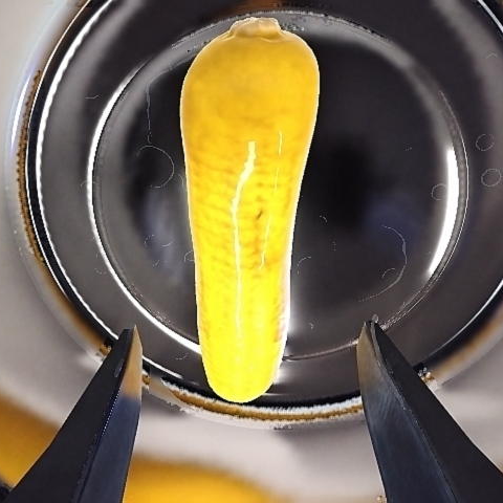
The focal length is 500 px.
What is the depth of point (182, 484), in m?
0.19
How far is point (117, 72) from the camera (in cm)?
16.5
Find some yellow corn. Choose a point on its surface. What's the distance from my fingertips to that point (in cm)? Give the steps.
Where the fingertips would meet: pixel (248, 332), depth ~ 13.1 cm
Yellow corn: pixel (256, 190), depth ~ 13.7 cm
Ahead = object depth - fingertip depth = 13.7 - 13.1 = 0.6 cm
Right of the fingertips ~ 0.2 cm
Down from the fingertips ~ -3.8 cm
Straight-line distance = sqrt(ahead**2 + right**2 + down**2) = sqrt(0.6**2 + 0.2**2 + (-3.8)**2) = 3.9 cm
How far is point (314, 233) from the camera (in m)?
0.18
